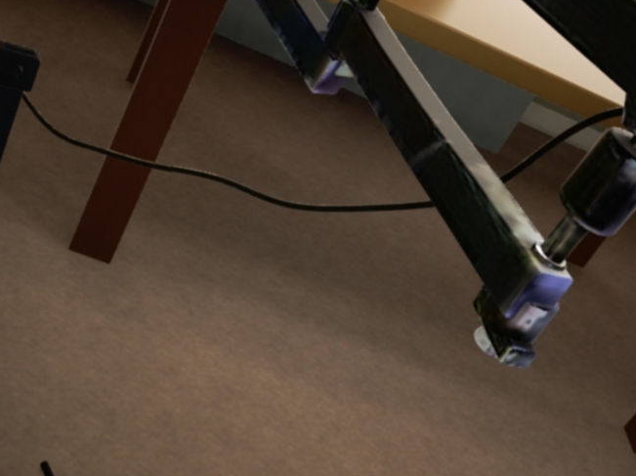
<question>From where this photo was taken, how far away is point (584, 161)? Roughly is fine.</question>
<answer>0.4 meters</answer>
<question>distance camera point (28, 384)
Roughly is fine.</question>
<answer>1.7 meters</answer>
<question>Estimate how far point (28, 384) lies from point (127, 204) in the physical scene. Roughly is fine.</question>
<answer>0.4 meters</answer>
<question>Which one is less deep in the scene, point (117, 283) or point (162, 441)?</question>
<answer>point (162, 441)</answer>
